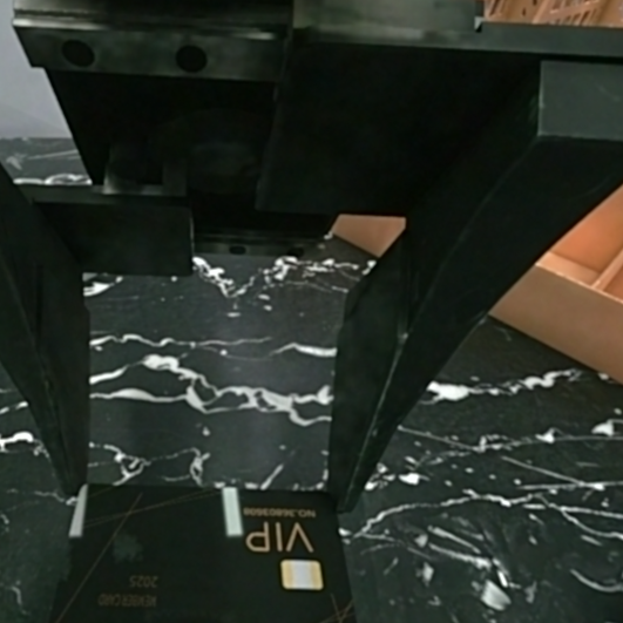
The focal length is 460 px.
Prompt: Is the spot at (337, 445) at less than 74 mm from the camera? Write 1 for yes and 0 for no.
Response: 0

Prompt: Is the black card at (131, 547) at less than 200 mm from the camera? Write 1 for yes and 0 for no.
Response: 1

Prompt: Is the spot at (149, 290) at less than 100 mm from the camera? Write 1 for yes and 0 for no.
Response: 0

Prompt: Is the spot at (190, 434) at less than 110 mm from the camera? Write 1 for yes and 0 for no.
Response: 0

